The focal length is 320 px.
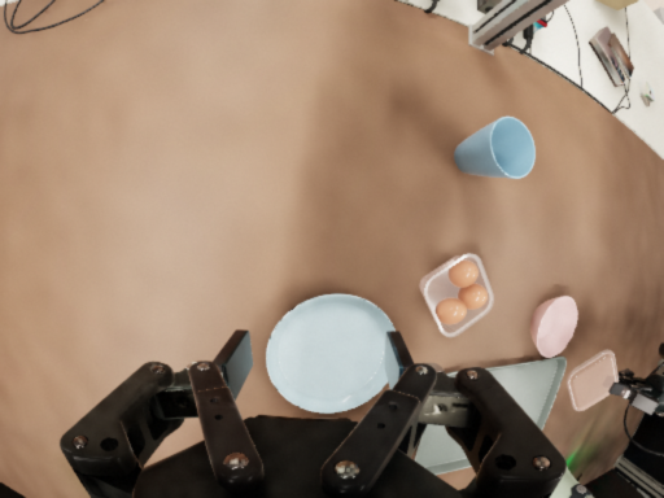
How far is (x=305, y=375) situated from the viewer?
433 mm

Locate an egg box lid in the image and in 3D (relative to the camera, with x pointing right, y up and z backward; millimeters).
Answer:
[597,378], at (445, -216, -369)

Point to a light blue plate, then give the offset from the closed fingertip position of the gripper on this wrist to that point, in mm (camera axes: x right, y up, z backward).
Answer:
(322, 337), offset (-6, -74, -268)

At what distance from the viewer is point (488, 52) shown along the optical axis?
427 mm

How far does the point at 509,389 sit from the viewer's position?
0.52 meters

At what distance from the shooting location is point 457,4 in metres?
0.41

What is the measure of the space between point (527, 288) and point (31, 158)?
0.88 m

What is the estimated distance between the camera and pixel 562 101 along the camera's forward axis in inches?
18.47

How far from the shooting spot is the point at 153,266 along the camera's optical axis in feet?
1.28

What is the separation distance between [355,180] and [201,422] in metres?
0.38

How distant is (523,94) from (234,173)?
50.9 cm

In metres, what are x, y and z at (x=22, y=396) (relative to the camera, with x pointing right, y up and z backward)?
(-0.609, -0.290, -0.361)

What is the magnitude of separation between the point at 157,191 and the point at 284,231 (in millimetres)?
185

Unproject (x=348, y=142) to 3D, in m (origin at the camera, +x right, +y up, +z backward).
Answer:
(0.022, 0.145, -0.414)

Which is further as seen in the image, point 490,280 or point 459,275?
point 490,280

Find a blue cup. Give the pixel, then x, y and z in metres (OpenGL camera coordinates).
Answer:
[503,152], at (0.248, 0.140, -0.398)

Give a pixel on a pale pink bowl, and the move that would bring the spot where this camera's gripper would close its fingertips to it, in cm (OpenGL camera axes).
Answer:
[549,322], offset (43.5, -9.5, -34.9)

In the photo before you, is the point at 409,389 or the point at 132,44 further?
the point at 132,44

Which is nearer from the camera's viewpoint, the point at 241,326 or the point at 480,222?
the point at 241,326

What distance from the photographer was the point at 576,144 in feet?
1.59

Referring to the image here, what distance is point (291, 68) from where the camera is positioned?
1.274 feet
